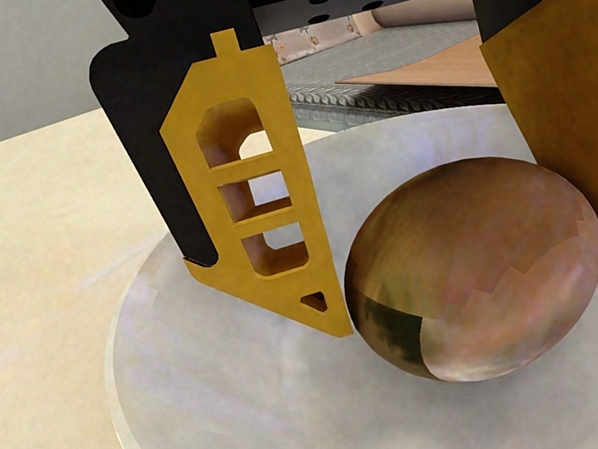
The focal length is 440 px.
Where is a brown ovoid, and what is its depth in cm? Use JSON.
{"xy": [480, 257], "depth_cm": 7.9}
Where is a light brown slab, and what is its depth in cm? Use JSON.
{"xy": [459, 62], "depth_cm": 73.6}
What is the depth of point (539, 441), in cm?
10.6
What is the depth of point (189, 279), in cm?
13.5
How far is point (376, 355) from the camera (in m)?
0.140
